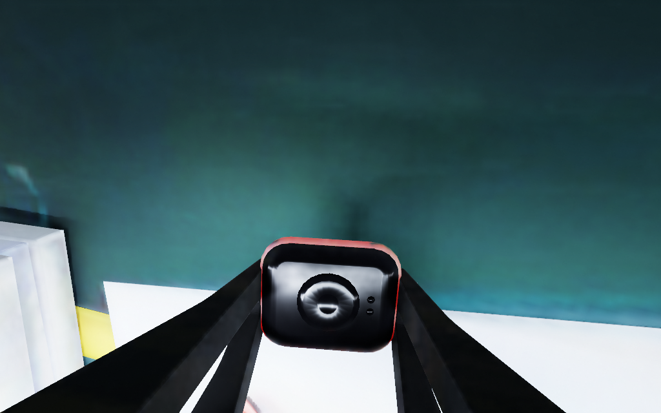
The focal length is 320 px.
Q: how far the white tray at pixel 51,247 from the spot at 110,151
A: About 0.064 meters
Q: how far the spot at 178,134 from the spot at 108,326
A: About 0.123 meters
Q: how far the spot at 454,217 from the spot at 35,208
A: About 0.223 meters
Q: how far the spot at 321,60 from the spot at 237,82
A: About 0.038 meters
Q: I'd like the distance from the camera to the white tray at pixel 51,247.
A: About 0.171 meters
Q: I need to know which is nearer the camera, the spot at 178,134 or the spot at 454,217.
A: The spot at 454,217
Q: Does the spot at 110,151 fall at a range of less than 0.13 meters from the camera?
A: Nope
